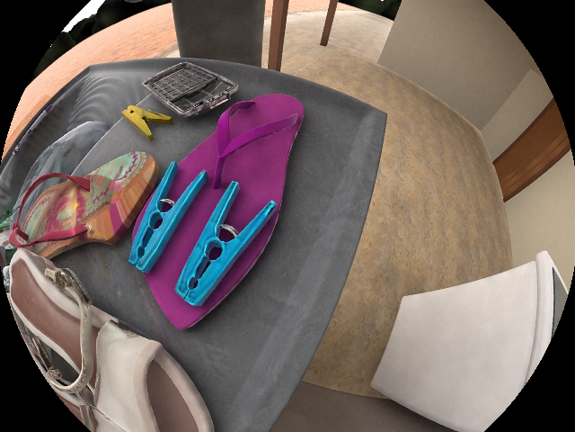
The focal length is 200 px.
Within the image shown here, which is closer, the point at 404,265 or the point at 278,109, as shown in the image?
the point at 278,109

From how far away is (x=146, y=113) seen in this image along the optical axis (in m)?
0.178

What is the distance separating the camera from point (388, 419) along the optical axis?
0.481 metres

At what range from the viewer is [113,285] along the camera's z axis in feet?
0.359

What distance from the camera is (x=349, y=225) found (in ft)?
0.428

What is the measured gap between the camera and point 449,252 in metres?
1.299

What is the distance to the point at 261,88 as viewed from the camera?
22.3 cm

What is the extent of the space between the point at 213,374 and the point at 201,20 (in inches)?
18.43

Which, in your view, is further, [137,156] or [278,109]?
[278,109]

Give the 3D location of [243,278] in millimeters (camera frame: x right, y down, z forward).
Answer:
(-29, 42, 129)

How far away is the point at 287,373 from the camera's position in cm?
8.8

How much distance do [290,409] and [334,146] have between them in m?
0.803

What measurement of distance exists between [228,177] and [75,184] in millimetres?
187

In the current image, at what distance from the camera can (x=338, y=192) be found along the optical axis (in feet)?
0.523

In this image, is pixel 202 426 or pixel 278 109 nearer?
pixel 202 426

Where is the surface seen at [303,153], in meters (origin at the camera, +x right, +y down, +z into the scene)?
(0.015, -0.058, 0.180)

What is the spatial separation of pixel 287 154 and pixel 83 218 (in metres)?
0.202
